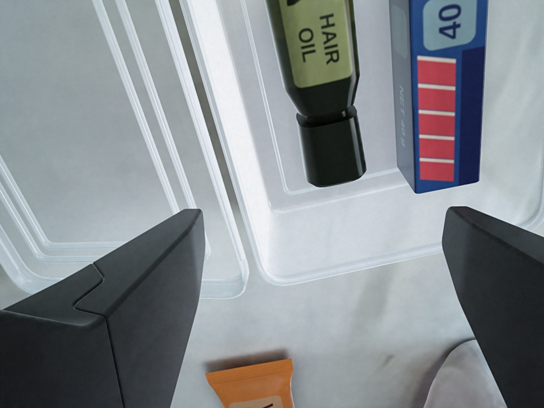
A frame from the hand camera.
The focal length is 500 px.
- distance between the green bottle near x=303, y=51 and the surface at x=309, y=158: 3.8 centimeters.
- the surface at x=228, y=398 depth: 25.1 centimeters.
- the green bottle near x=303, y=51 depth estimate: 15.3 centimeters.
